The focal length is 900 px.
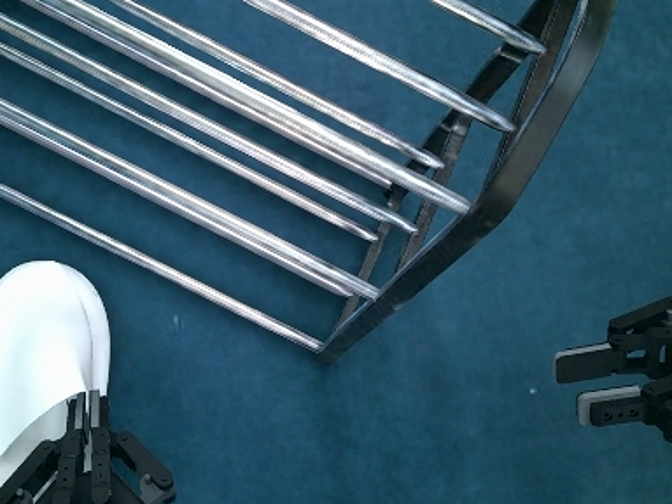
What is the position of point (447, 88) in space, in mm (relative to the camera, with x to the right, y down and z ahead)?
(61, -90, 497)

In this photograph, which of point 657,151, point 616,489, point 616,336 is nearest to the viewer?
point 616,336

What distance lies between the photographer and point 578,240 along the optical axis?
2.943 feet

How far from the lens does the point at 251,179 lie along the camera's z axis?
0.803 metres

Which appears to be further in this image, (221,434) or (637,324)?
(221,434)

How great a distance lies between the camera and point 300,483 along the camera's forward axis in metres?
0.753

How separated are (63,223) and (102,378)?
0.134 m

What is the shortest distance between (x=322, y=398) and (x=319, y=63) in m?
0.327

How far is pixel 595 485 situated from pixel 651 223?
275mm

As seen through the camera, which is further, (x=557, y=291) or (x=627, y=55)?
(x=627, y=55)

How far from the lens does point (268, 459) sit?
0.752 m

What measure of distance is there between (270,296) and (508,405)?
0.778 ft

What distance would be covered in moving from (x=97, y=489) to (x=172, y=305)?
195 millimetres

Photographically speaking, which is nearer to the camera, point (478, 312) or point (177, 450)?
point (177, 450)

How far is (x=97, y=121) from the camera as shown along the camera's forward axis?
2.647 ft

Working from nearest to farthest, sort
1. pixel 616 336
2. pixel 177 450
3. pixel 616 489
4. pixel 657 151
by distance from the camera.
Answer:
pixel 616 336, pixel 177 450, pixel 616 489, pixel 657 151

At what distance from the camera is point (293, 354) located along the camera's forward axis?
30.95 inches

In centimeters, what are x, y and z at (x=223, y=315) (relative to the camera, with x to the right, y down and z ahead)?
(-9.8, 5.5, 78.1)

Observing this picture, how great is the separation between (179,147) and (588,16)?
0.457 meters

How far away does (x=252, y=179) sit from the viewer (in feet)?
2.633

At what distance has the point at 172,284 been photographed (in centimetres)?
77.8

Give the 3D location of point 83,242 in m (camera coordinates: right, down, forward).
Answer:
(-0.217, -0.008, 0.769)

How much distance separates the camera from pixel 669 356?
593 millimetres
